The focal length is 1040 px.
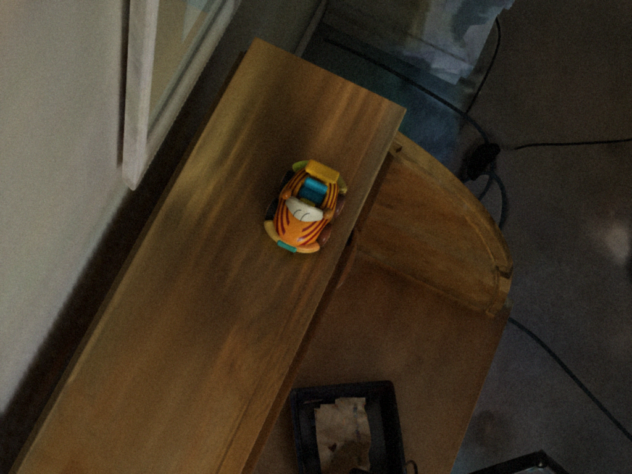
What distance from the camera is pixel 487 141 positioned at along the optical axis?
278.3 centimetres

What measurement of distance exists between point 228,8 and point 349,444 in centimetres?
73.7

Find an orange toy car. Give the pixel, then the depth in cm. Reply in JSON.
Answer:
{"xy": [307, 190], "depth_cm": 129.7}

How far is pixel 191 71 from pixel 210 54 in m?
0.05

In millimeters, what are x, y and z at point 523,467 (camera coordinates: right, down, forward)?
(293, 326, 1464)

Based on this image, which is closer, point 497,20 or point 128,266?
point 128,266

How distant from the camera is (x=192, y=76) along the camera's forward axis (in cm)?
123.4

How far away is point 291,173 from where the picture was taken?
4.310 feet

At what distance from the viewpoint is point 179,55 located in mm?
1157

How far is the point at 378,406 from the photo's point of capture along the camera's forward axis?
1.70 m

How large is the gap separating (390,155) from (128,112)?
0.50 meters

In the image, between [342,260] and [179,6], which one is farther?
[342,260]

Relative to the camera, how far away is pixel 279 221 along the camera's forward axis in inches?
50.42

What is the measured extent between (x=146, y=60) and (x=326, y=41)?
6.272ft

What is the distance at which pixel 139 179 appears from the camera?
1.19 meters

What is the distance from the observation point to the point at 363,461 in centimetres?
161.5

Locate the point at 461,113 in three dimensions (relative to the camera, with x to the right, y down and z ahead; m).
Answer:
(0.394, -0.333, 2.800)

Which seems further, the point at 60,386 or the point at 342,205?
the point at 342,205
